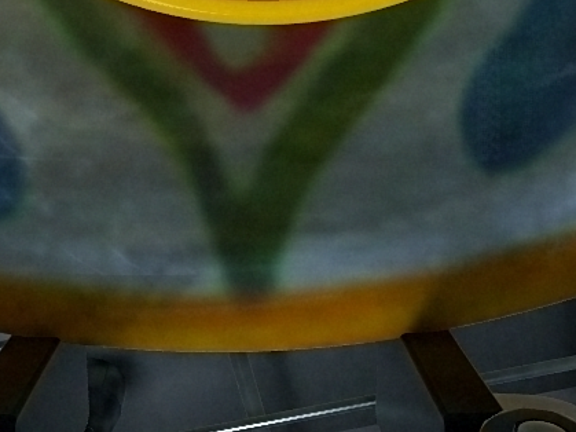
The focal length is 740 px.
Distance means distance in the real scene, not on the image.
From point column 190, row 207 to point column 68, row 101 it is 2.0 centimeters.
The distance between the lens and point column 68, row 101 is 8.8 centimeters.
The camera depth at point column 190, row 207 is 9.3 centimeters.
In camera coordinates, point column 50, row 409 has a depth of 9.5 centimeters.
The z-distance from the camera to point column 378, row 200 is 9.5 centimeters.
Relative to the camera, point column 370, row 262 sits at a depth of 9.7 centimeters.
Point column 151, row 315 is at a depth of 9.8 centimeters.
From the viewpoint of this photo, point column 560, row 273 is 10.0 centimeters away.
